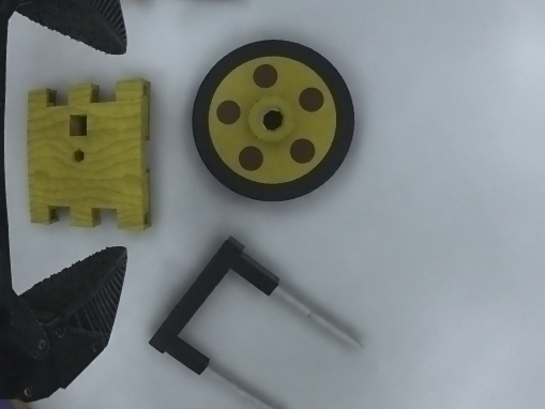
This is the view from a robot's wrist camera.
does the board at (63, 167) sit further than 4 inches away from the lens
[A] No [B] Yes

B

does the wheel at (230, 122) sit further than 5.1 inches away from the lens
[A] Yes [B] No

A

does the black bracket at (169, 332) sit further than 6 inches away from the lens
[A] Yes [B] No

A

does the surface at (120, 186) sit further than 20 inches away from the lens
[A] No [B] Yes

A

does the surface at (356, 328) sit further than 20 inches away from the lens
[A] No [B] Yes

A

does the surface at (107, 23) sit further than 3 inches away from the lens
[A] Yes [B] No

A

